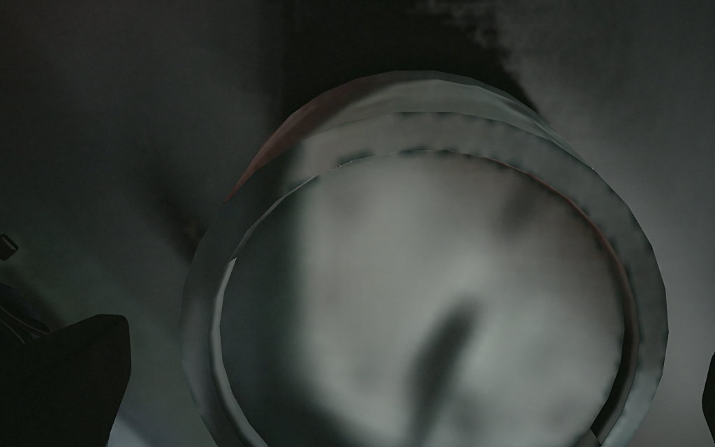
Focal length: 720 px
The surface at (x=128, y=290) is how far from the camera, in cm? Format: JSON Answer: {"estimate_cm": 16.3}
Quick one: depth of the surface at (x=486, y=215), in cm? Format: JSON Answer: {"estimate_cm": 10.7}
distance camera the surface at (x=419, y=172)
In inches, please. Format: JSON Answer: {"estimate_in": 4.2}
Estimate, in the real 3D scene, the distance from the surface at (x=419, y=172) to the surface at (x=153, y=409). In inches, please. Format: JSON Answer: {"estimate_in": 4.1}
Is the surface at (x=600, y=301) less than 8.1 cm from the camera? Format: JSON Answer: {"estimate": false}
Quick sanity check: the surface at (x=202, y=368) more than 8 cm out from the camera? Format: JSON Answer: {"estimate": true}
